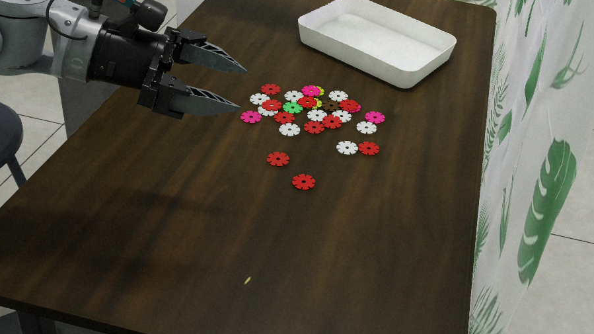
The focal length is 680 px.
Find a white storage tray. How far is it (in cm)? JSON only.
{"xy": [354, 28], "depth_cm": 134.6}
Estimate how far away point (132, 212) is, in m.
0.87
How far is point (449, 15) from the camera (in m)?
1.45
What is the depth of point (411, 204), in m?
0.94
